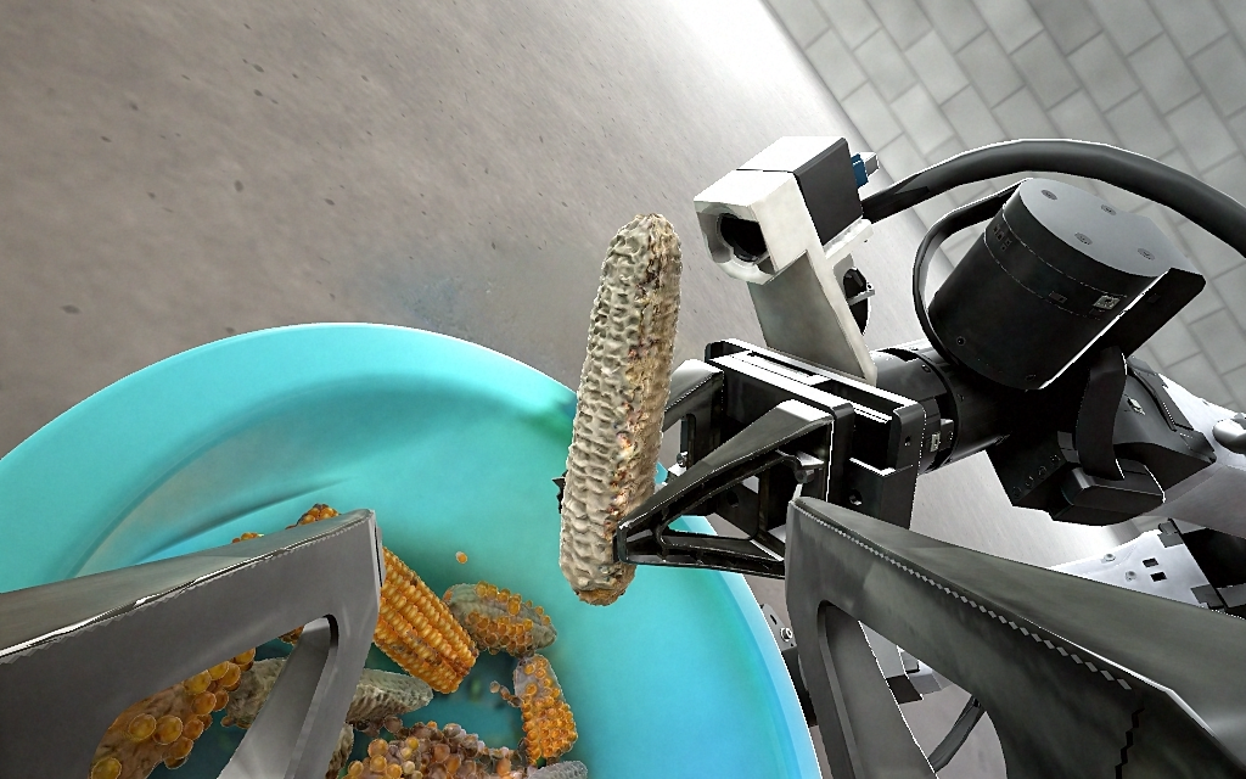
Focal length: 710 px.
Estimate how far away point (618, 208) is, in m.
0.981
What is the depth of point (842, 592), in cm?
8.3
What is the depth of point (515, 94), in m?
0.920
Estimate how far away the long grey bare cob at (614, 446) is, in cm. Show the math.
True size ~ 12.5 cm
Endpoints: (590, 604), (652, 213)
Size in the image = sqrt((652 - 590)**2 + (604 - 213)**2) = 396 px
Depth = focal length * true size / size in the image = 710 * 12.5 / 396 = 22.4 cm
